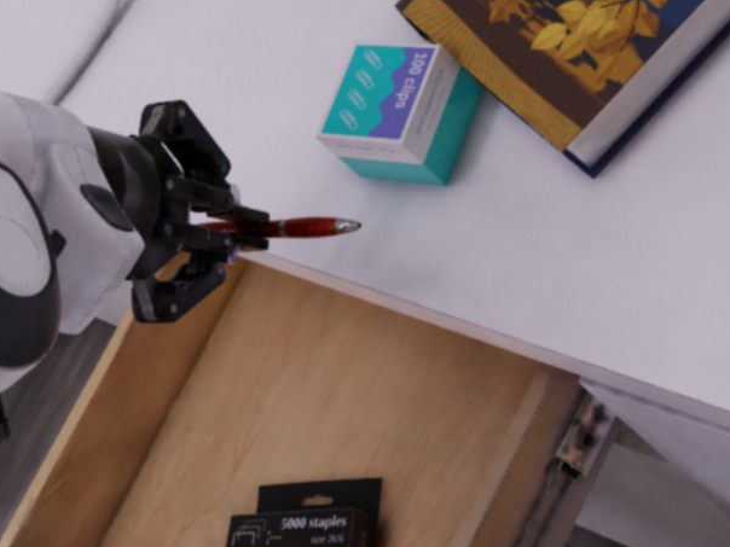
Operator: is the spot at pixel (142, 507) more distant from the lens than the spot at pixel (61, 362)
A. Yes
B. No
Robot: B
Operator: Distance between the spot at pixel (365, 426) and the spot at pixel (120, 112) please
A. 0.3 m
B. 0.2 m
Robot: A
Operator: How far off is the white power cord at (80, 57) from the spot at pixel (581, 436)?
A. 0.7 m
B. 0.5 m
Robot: B
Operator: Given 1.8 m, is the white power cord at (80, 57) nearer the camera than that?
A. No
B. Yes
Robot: B
